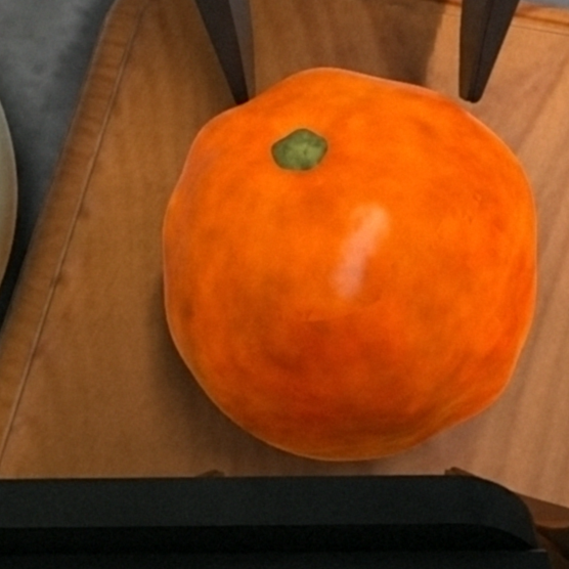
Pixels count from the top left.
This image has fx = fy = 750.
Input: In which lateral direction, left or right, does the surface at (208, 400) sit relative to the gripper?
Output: left
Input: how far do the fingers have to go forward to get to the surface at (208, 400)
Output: 30 millimeters
